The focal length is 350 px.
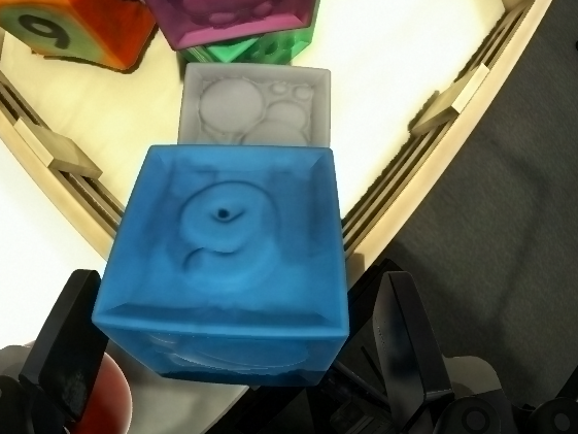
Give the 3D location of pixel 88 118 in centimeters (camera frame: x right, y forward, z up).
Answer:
(-11.1, 16.9, 5.5)

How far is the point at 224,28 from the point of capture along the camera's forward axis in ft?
0.375

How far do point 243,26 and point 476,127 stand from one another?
1044 millimetres

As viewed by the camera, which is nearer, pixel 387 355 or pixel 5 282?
pixel 387 355

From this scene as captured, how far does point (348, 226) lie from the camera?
0.167 m

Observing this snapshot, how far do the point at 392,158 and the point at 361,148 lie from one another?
1.7cm

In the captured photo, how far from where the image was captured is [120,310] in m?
0.067

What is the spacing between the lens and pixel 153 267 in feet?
0.249

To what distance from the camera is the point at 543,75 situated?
97.4cm

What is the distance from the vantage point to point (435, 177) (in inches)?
5.04

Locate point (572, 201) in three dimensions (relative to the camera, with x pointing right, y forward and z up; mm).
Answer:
(1002, 970, 51)

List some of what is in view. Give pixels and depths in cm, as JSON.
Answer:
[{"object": "blue cube", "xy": [176, 302], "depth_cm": 7.1}]

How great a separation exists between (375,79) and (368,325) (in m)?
0.853

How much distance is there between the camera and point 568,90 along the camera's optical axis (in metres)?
0.980

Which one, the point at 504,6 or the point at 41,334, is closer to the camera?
the point at 41,334

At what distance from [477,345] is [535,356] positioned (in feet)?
0.922

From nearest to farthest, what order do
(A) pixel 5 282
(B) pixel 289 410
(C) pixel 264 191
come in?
(C) pixel 264 191
(A) pixel 5 282
(B) pixel 289 410

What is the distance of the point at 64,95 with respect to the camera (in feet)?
0.551
